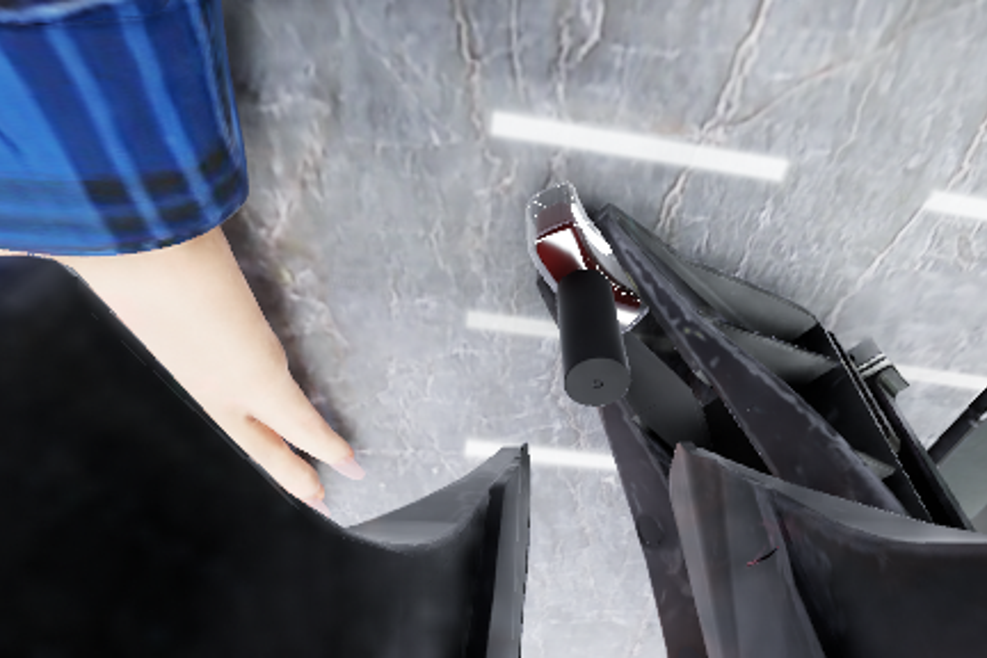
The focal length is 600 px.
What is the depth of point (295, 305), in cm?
19.5
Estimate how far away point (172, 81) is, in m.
0.109
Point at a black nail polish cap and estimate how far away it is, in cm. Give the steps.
Pixel: (588, 375)
Opposite edges: (559, 340), (620, 335)
Size in the image = sqrt((620 - 559)**2 + (340 - 335)**2) = 61 px
Physical size ~ 1.4 cm
Distance from the camera = focal length * physical size / size in the image = 600 * 1.4 / 61 = 13.8 cm
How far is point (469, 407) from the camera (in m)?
0.227
